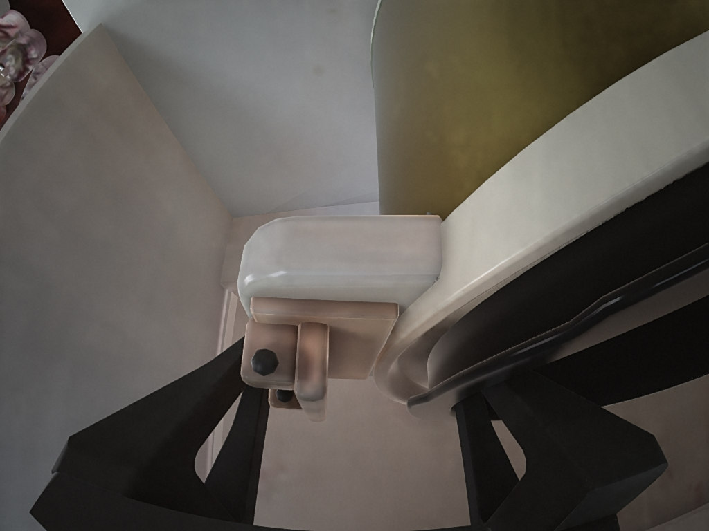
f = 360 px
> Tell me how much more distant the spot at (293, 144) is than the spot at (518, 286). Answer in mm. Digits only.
264
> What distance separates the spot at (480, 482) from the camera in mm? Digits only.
83
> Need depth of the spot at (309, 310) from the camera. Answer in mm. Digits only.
65
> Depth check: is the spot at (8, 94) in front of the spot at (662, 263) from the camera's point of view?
no
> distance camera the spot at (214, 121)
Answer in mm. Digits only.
297
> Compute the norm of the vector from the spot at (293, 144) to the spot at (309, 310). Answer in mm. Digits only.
295
